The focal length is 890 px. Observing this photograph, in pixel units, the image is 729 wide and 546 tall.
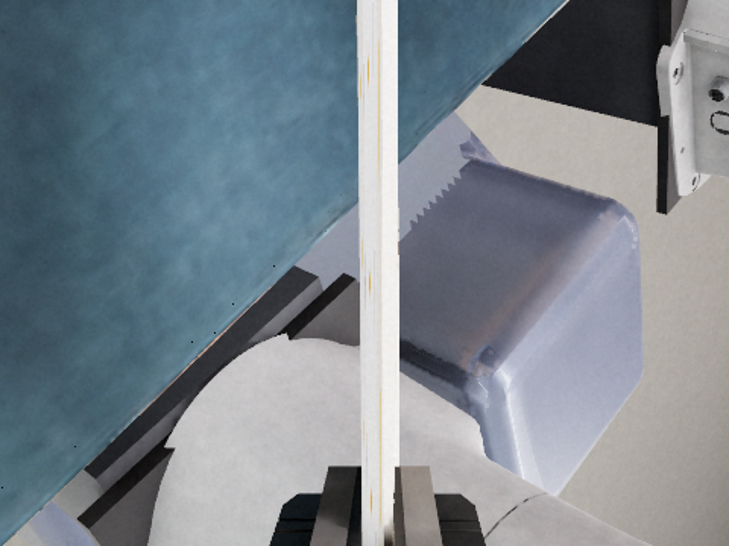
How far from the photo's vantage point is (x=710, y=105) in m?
0.672

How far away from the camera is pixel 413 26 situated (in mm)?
426

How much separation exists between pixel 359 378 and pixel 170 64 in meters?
0.169

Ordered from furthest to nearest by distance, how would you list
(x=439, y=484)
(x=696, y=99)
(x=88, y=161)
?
(x=696, y=99), (x=439, y=484), (x=88, y=161)

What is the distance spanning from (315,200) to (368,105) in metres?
0.297

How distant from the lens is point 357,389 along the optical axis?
0.406 m

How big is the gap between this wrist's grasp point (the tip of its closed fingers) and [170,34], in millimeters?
230

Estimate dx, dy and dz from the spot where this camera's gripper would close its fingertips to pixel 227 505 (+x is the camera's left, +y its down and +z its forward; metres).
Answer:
(0.060, 0.053, 0.223)

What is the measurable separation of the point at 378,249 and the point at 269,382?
285mm

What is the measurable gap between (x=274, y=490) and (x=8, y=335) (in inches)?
4.86

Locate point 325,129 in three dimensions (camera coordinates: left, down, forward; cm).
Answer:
(1.8, -6.5, 40.3)

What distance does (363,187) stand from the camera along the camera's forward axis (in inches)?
4.70

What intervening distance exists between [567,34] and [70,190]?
499mm

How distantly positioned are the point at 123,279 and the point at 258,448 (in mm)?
92

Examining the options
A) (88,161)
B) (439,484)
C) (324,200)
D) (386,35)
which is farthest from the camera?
(324,200)

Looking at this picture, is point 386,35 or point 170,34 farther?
point 170,34

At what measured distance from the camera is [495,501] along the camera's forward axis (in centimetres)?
34.6

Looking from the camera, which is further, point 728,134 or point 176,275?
point 728,134

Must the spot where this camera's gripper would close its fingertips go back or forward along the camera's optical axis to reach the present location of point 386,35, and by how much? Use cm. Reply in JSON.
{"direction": "back", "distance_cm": 2.8}

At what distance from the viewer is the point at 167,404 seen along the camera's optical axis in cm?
39.4

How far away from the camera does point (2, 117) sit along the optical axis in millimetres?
287

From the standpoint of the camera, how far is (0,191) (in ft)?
0.967

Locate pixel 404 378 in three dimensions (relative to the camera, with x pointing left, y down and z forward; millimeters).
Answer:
(-20, 53, 444)

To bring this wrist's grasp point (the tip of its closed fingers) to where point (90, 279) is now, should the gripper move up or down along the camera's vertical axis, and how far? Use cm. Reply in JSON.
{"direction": "up", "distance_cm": 4.2}

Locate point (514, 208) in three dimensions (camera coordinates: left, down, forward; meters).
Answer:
(-0.111, -0.048, 0.661)

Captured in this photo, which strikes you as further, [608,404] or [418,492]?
[608,404]

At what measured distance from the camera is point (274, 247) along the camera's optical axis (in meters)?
0.403
